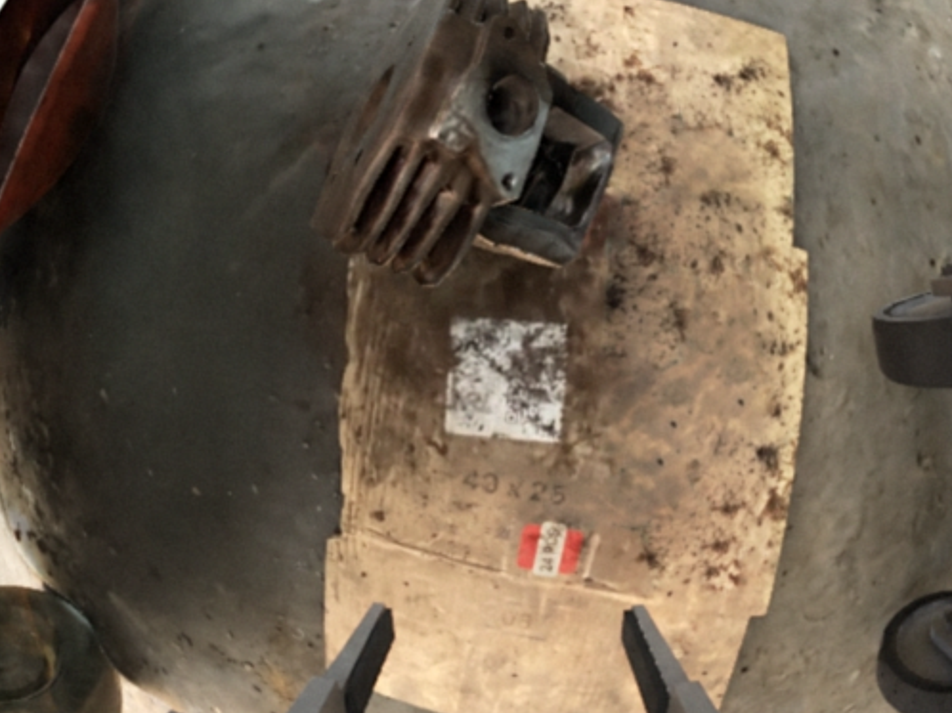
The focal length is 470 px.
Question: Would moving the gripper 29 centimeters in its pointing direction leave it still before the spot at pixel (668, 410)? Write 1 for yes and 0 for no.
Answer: 0

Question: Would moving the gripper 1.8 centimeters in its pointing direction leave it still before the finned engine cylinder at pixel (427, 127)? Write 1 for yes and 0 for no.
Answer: 1

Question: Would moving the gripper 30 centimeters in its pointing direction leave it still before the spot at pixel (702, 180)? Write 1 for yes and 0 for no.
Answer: 0

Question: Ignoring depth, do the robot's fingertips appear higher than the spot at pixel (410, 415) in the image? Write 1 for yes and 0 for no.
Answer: 0.

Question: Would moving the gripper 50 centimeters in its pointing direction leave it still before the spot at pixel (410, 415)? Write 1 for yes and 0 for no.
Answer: 0

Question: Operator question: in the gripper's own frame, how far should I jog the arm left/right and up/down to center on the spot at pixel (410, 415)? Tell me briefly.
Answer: It's 8.1 centimeters left and 3.5 centimeters up.

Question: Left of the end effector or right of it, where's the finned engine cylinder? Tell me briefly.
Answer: Left, as far as I can tell.

